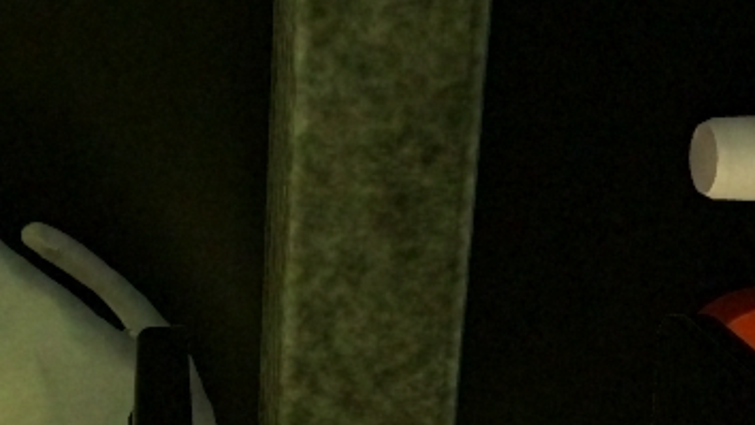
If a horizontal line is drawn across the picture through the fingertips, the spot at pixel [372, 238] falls above it.
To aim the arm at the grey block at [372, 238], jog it 0.000 m left and 0.007 m up.
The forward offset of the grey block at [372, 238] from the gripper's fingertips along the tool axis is 0.040 m.
